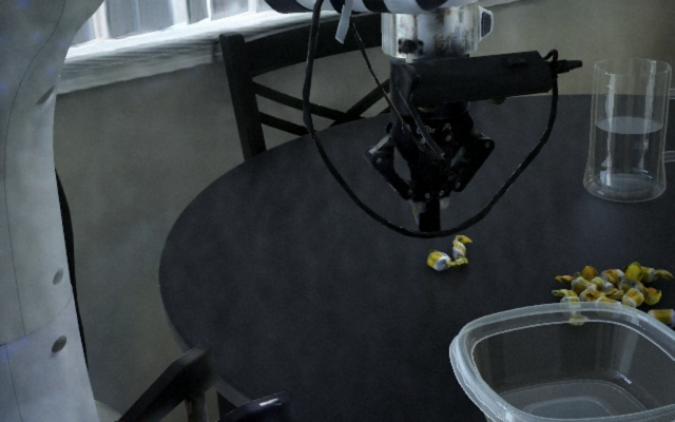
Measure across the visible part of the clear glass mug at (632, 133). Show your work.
True size ~ 17.3 cm
Endpoints: (626, 201), (639, 58)
Size in pixels = sqrt((639 - 626)**2 + (201 - 58)**2) = 144 px
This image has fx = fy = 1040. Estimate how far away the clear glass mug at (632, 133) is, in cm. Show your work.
Depth = focal length * true size / size in pixels = 1040 * 17.3 / 144 = 124.9 cm
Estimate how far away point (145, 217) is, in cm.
156.5
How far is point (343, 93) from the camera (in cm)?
173.2
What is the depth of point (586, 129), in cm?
148.0
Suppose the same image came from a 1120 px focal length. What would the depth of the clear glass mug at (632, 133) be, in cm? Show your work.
Depth = focal length * true size / size in pixels = 1120 * 17.3 / 144 = 134.6 cm
